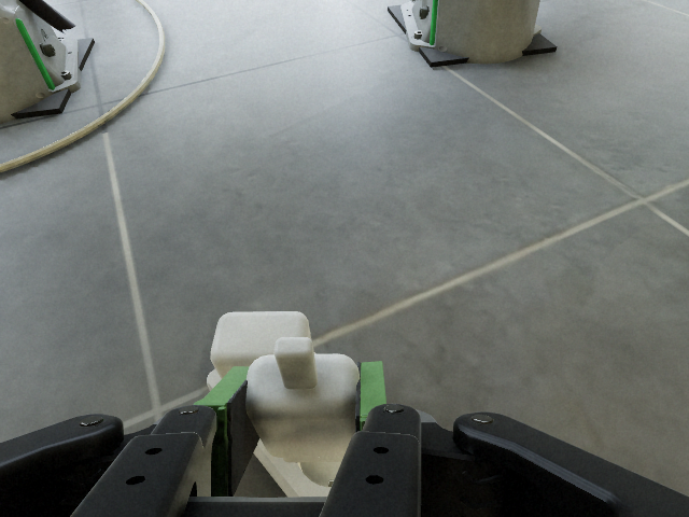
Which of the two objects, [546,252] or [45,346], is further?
[546,252]

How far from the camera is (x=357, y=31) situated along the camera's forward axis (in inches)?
24.02

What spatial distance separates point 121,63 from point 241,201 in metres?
0.35

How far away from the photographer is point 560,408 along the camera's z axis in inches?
9.54

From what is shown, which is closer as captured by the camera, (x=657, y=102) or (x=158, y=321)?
(x=158, y=321)

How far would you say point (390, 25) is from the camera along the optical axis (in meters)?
0.62

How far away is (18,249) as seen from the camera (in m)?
0.34

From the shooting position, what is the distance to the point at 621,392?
0.812 ft

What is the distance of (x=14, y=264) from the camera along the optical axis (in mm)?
329

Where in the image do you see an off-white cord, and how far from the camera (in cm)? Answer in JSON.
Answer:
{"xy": [131, 95], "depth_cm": 48.8}

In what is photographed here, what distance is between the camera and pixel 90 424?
86 millimetres

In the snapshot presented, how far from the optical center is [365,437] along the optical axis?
0.07 meters

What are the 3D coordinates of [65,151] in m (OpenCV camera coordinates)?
(-0.285, -0.109, 0.430)

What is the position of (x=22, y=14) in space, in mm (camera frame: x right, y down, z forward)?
(-360, -272, 470)

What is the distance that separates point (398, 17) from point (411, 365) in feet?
1.83

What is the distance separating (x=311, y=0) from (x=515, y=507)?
78.6 centimetres

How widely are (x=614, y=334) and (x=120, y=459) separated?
297 millimetres

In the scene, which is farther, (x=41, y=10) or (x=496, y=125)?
(x=41, y=10)
